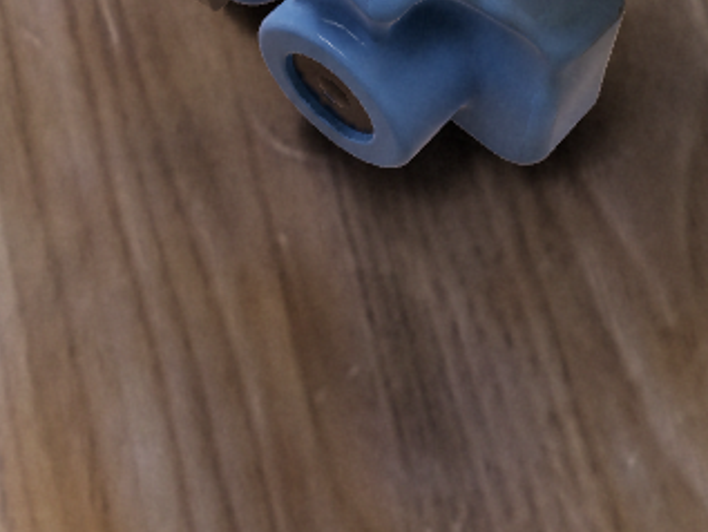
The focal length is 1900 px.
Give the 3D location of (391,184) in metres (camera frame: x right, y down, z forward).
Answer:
(0.007, -0.016, 0.376)

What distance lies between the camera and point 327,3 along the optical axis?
0.34 metres

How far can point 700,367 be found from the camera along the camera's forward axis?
36.3cm

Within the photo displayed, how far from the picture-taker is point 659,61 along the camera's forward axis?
0.39m

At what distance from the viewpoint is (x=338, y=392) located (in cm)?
36.0

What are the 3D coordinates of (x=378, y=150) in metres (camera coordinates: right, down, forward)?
(0.005, -0.022, 0.357)

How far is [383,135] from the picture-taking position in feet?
1.15

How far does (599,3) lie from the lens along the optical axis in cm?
33.5

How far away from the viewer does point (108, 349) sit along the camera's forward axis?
14.27 inches

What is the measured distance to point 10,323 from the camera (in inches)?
14.33

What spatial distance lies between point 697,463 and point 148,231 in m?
0.11

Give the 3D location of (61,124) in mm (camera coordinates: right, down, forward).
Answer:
(-59, -29, 379)

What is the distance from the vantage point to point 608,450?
357mm
